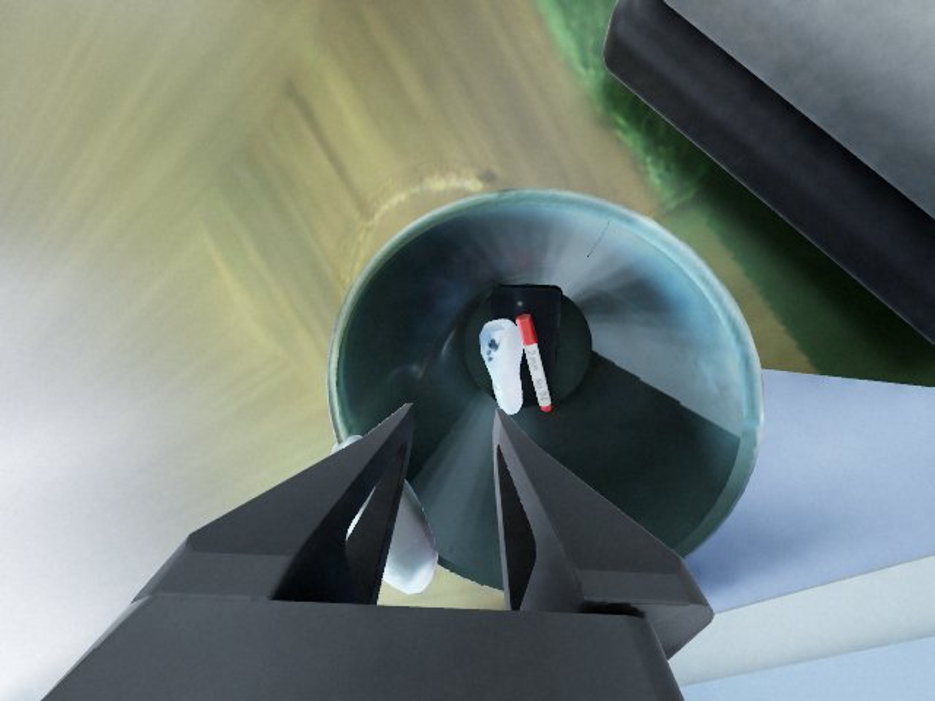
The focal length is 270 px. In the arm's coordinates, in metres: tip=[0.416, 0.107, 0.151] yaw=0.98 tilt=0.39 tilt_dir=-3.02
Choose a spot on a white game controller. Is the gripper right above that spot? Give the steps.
White game controller: at (495, 349)
Where the gripper would land: (507, 344)
Offset right in the picture ≈ -0.013 m
Offset up in the picture ≈ -0.008 m
Picture right, in the arm's axes = (cos(yaw), sin(yaw)) = (cos(0.98), sin(0.98)) = (0.557, 0.830)
Picture up, in the arm's axes = (-sin(yaw), cos(yaw)) = (-0.830, 0.557)
Move = offset right · picture right + offset up · picture up = -0.013 · (0.557, 0.830) + (-0.008) · (-0.830, 0.557) = (-0.001, -0.015) m
New position = tip + move = (0.416, 0.107) + (-0.001, -0.015) = (0.415, 0.092) m
Distance to move = √((-0.001)² + (-0.015)²) = 0.015 m
Lined up (within 0.02 m)? 0.015 < 0.02, so yes
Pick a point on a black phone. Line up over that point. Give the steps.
Black phone: at (504, 301)
Where the gripper would land: (507, 344)
Offset right in the picture ≈ -0.012 m
Offset up in the picture ≈ 0.049 m
Picture right, in the arm's axes = (cos(yaw), sin(yaw)) = (cos(0.98), sin(0.98)) = (0.557, 0.830)
Picture up, in the arm's axes = (-sin(yaw), cos(yaw)) = (-0.830, 0.557)
Move = offset right · picture right + offset up · picture up = -0.012 · (0.557, 0.830) + 0.049 · (-0.830, 0.557) = (-0.047, 0.017) m
New position = tip + move = (0.416, 0.107) + (-0.047, 0.017) = (0.369, 0.124) m
Distance to move = √((-0.047)² + 0.017²) = 0.050 m
Lined up to begin with (within 0.02 m)? 0.050 ≥ 0.02, so no
